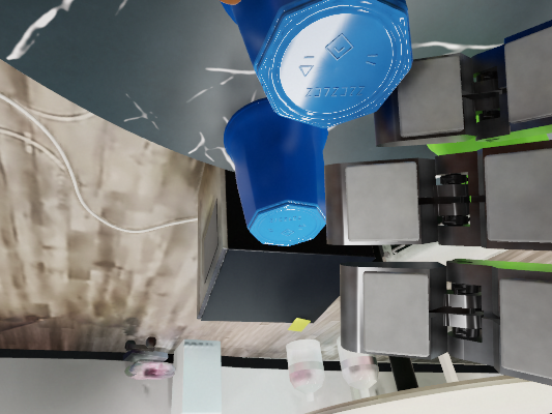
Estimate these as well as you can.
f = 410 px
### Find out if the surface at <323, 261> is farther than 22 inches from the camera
yes

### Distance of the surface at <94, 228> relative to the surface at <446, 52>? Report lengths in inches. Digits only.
62.8

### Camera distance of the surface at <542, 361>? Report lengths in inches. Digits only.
4.5

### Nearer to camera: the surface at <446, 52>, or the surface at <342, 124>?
surface at <446, 52>

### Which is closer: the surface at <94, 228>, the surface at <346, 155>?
surface at <346, 155>

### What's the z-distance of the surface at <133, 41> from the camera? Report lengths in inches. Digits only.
8.8

